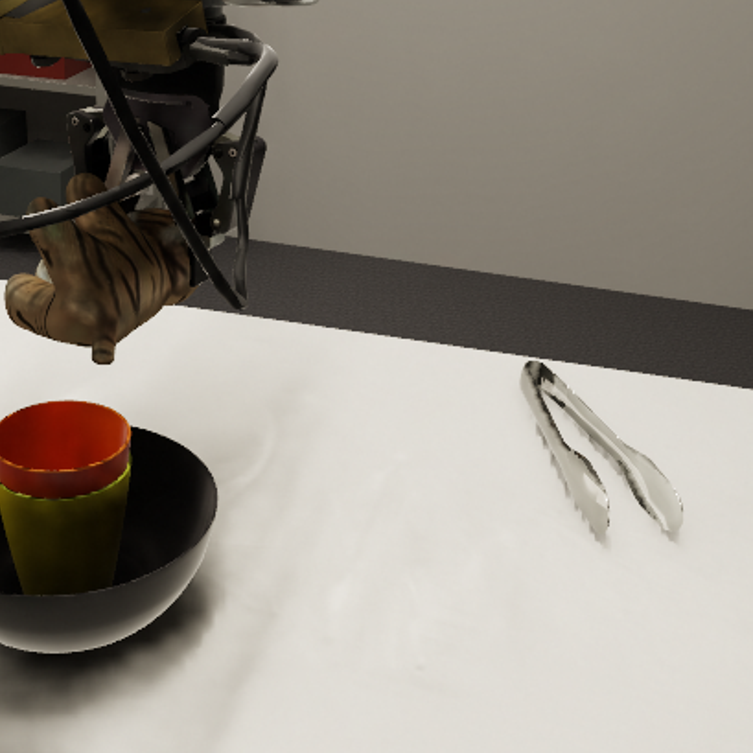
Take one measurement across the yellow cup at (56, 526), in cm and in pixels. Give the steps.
Physical span: about 6.4 cm
Opposite edges: (5, 531), (122, 520)
Span in pixels = sqrt((122 - 5)^2 + (531 - 520)^2) = 118 px
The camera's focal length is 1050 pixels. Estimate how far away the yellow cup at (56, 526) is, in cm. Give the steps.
Depth = focal length * physical span / span in pixels = 1050 * 6.4 / 118 = 56.9 cm
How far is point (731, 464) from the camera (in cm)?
80.0
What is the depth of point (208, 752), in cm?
52.3
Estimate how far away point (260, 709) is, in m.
0.550
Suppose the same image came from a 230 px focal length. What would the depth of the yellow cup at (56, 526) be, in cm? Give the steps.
Depth = focal length * physical span / span in pixels = 230 * 6.4 / 118 = 12.5 cm
